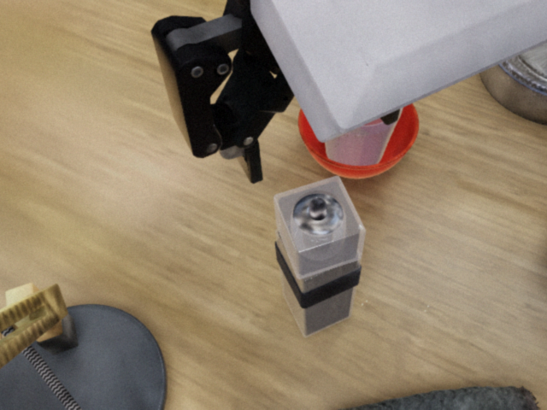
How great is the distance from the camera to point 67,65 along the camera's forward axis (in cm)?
63.4

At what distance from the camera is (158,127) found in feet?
1.881

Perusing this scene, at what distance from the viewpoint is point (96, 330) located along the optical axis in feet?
1.465

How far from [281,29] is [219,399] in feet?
1.198

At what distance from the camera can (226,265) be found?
0.481m

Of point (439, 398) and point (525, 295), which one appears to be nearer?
point (439, 398)

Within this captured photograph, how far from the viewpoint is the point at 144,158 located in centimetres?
55.2

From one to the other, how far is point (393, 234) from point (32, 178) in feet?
1.195

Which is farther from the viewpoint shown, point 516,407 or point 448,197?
point 448,197

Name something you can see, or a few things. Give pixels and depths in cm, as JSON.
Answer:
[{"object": "cable", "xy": [26, 352], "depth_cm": 34.6}]

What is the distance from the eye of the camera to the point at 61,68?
632mm

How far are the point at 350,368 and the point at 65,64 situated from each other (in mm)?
477

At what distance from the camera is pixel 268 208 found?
510 mm

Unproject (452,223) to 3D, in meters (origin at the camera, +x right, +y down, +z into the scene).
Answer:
(0.163, 0.017, 0.490)

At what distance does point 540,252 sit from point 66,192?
44.9 cm

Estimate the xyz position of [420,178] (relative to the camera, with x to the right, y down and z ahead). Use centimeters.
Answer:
(14.1, -2.5, 51.8)

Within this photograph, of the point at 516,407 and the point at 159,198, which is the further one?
the point at 159,198

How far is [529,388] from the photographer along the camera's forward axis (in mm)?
410
